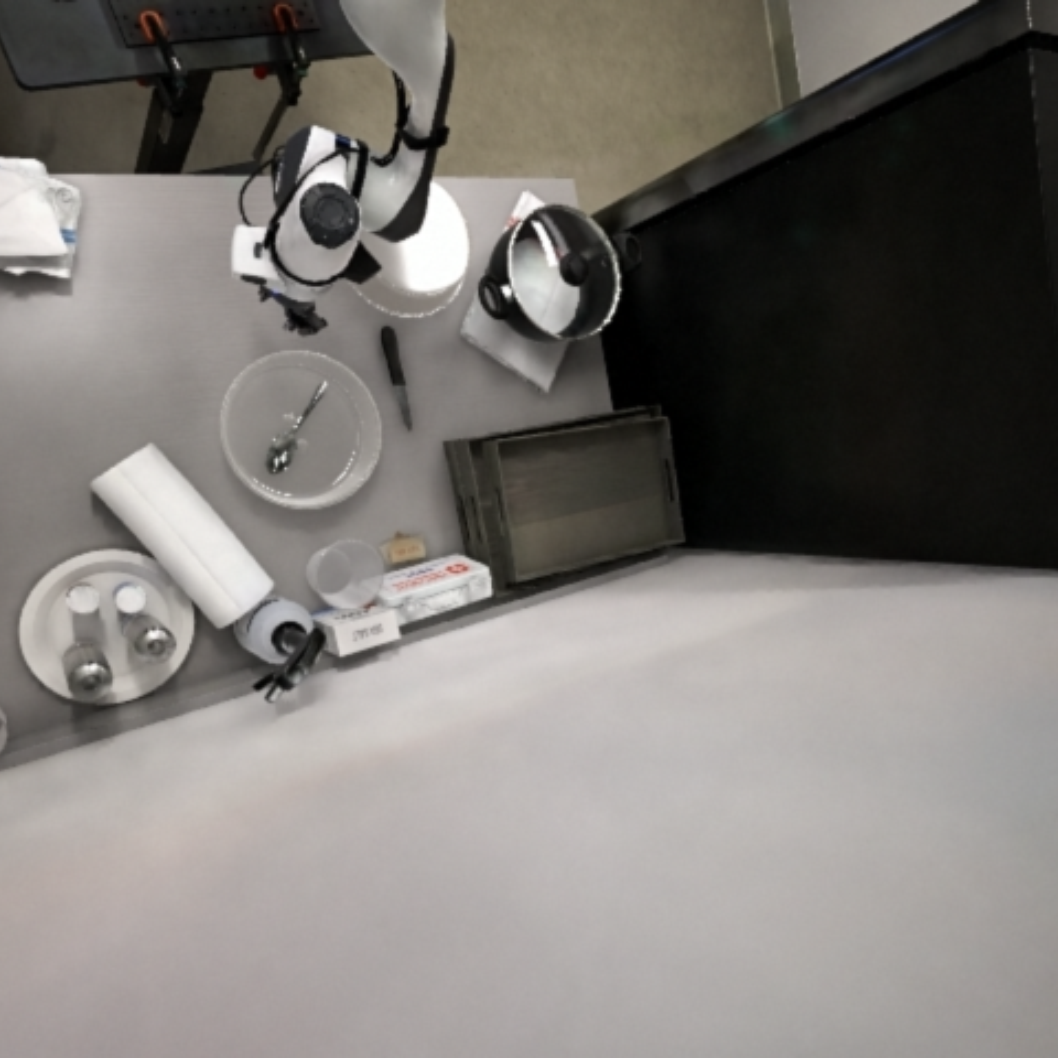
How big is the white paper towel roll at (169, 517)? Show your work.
True size ≈ 27.5 cm
Opposite edges: (120, 462), (250, 608)
Size in the image = √((250 − 120)² + (608 − 462)²) = 195 px
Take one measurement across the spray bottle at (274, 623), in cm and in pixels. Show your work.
True size ≈ 9.4 cm
Opposite edges: (251, 652), (293, 601)
Size in the image = √((293 − 251)² + (652 − 601)²) = 66 px
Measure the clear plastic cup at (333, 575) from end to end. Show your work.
True size ≈ 12.0 cm
Opposite edges: (306, 575), (382, 575)
Size in the image = 382 − 306 = 76 px
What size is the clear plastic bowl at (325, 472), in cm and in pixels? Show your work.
True size ≈ 25.3 cm
Opposite edges: (220, 429), (381, 429)
Size in the image = 381 − 220 = 161 px
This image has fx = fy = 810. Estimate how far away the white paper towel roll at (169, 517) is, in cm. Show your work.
Distance = focal length × true size / size in the image = 810 × 27.5 / 195 = 114.2 cm
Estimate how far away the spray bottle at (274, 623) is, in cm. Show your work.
Distance = focal length × true size / size in the image = 810 × 9.4 / 66 = 115.4 cm
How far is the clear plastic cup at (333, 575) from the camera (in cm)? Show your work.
Distance = focal length × true size / size in the image = 810 × 12.0 / 76 = 127.9 cm
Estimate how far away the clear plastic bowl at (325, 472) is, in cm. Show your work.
Distance = focal length × true size / size in the image = 810 × 25.3 / 161 = 127.3 cm
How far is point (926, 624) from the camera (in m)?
0.968
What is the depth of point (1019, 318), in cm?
104.2
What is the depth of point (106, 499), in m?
1.143
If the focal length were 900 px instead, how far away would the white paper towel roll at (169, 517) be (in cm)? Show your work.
Distance = focal length × true size / size in the image = 900 × 27.5 / 195 = 126.9 cm
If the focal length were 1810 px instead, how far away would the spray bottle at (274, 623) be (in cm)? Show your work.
Distance = focal length × true size / size in the image = 1810 × 9.4 / 66 = 257.8 cm
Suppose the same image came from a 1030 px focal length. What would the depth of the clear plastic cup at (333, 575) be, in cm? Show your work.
Distance = focal length × true size / size in the image = 1030 × 12.0 / 76 = 162.6 cm
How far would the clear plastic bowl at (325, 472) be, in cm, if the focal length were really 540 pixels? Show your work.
Distance = focal length × true size / size in the image = 540 × 25.3 / 161 = 84.9 cm
